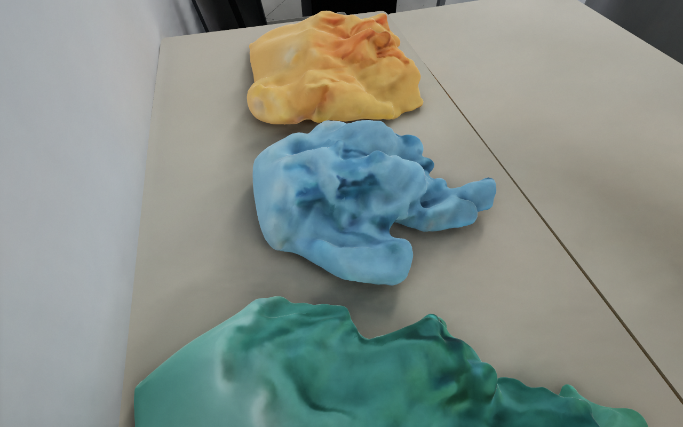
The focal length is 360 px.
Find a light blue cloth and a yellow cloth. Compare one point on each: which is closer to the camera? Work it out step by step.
Light blue cloth: pixel (314, 216), depth ≈ 35.6 cm
Yellow cloth: pixel (324, 66), depth ≈ 47.8 cm
Compare the depths: 35.6 < 47.8
Closer: light blue cloth
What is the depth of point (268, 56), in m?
0.531
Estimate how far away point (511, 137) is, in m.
0.484
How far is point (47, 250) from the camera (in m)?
0.239
